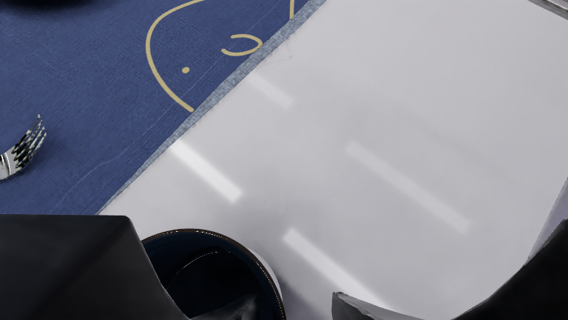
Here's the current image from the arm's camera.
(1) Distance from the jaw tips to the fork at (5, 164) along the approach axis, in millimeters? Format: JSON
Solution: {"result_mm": 109}
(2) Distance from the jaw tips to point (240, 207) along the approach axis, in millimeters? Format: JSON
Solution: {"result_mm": 88}
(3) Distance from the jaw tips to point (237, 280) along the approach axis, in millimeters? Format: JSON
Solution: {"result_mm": 51}
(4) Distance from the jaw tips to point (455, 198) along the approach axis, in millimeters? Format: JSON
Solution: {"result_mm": 92}
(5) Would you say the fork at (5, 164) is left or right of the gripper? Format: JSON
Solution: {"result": "left"}
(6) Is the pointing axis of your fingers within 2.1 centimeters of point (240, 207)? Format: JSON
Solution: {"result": false}
